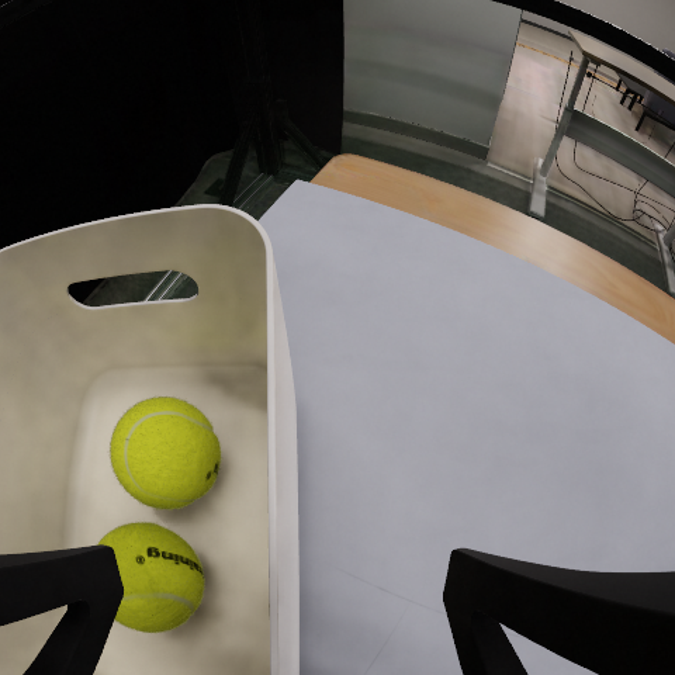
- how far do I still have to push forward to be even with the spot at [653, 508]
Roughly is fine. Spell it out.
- eleven centimetres
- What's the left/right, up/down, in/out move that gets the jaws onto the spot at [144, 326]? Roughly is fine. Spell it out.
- nine centimetres to the left, six centimetres up, fourteen centimetres forward
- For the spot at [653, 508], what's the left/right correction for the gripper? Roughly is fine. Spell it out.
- twenty-nine centimetres to the right
